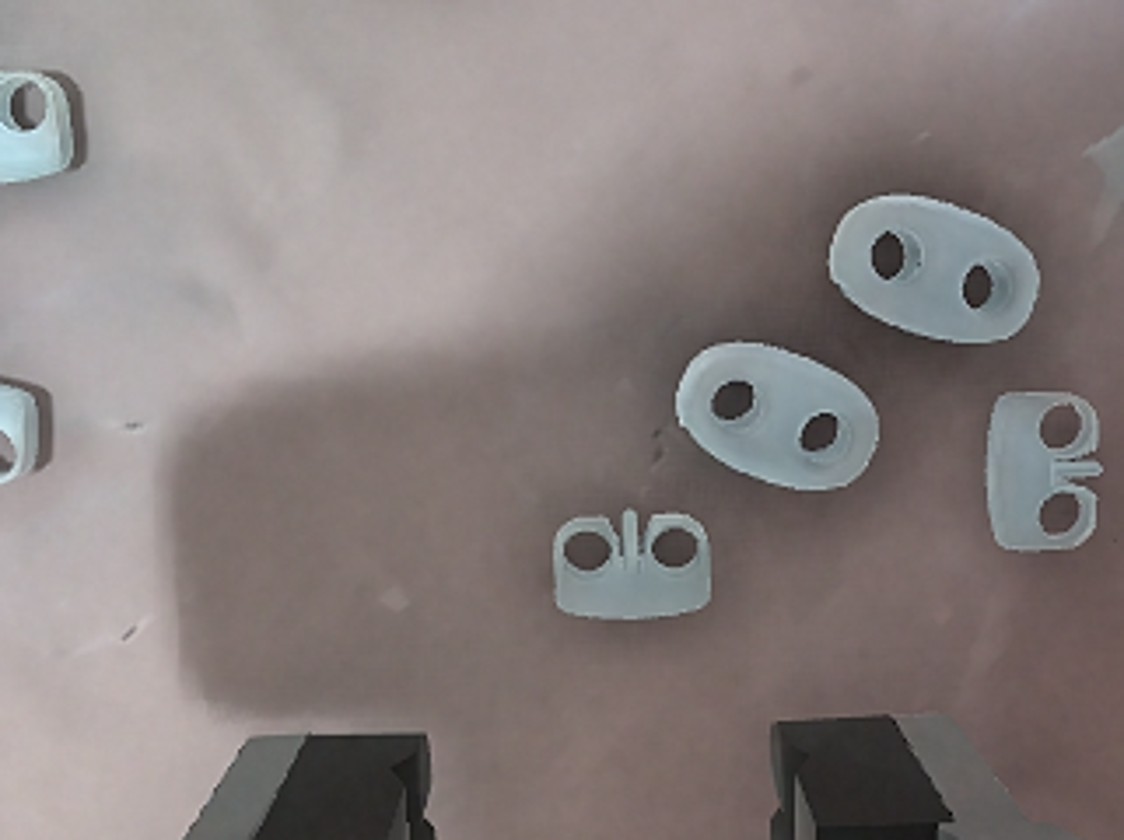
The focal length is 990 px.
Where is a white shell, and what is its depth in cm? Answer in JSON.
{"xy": [775, 390], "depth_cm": 10.4}
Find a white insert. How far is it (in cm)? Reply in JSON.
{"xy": [646, 582], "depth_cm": 11.2}
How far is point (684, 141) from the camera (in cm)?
11.0
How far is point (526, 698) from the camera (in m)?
0.12
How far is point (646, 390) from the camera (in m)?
0.11
